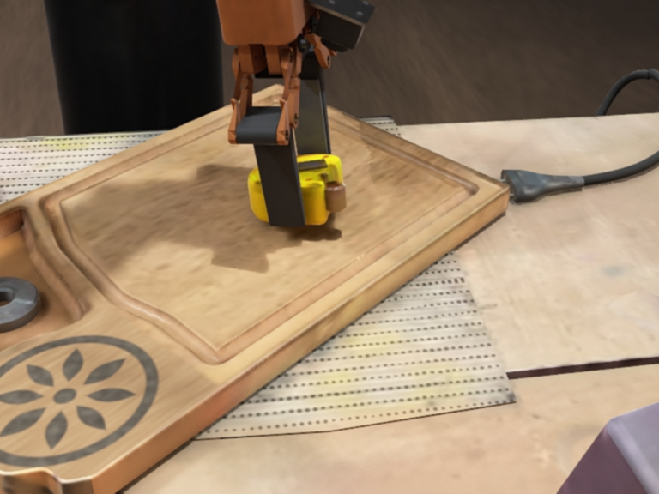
- Is distance camera to pixel (334, 213) smaller than 30 centimetres? Yes or no?
- No.
- Please determine how far apart the grey metal ring near (1, 321) and the beige mat near (379, 358) are. Don't use digits.
- Twenty centimetres.
- Give me the depth of pixel (343, 154). Don't use digits.
- Sixty-four centimetres.
- Checking: how far is pixel (209, 262) from pixel (356, 399)? Don't use digits.
- Twelve centimetres.
- Tell me how far it is between pixel (609, 226) and pixel (334, 213). Don't use digits.
- Nineteen centimetres.
- What's the z-distance of pixel (356, 399) from the camera? Don't use digits.
- Forty-seven centimetres.
